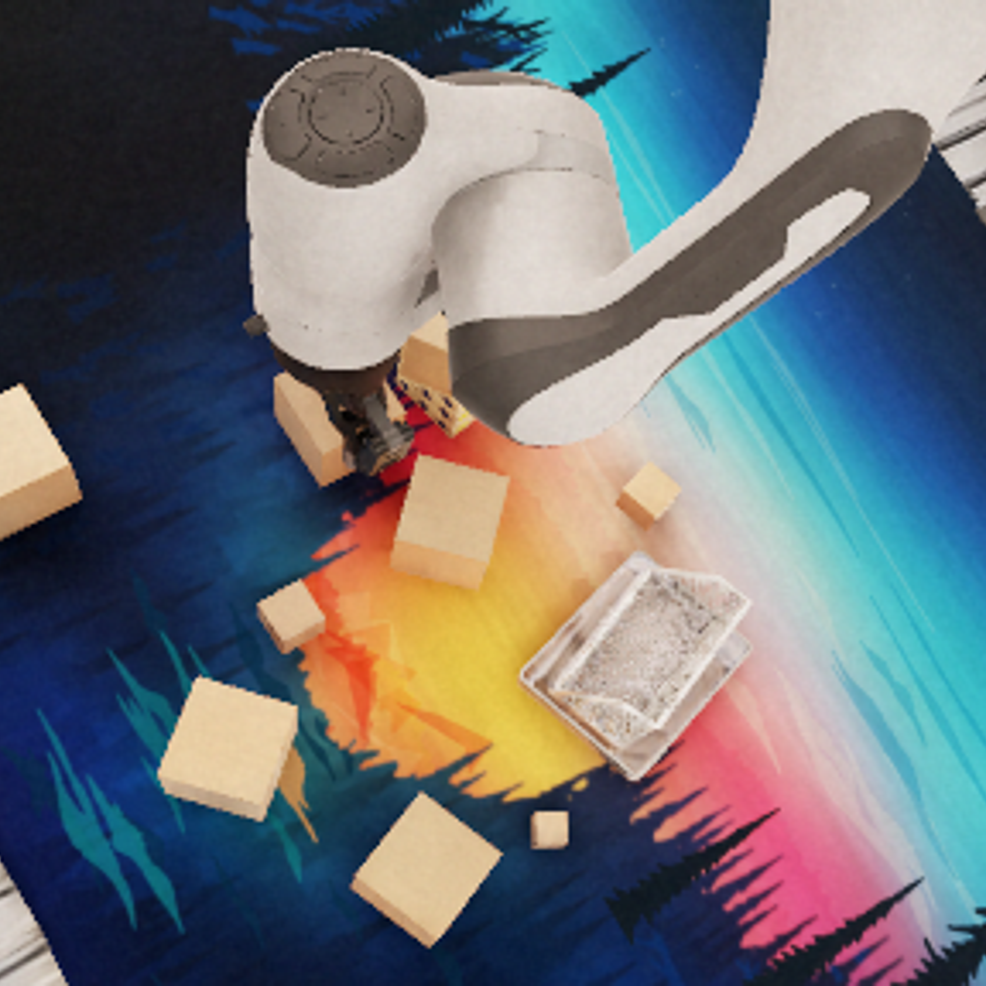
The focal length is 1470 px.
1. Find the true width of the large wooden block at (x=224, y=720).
6.3 cm
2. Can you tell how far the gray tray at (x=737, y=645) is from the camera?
98.7 cm
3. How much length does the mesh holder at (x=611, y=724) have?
12.0 cm
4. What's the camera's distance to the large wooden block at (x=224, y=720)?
84.2 cm
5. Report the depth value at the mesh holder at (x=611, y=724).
92.2 cm
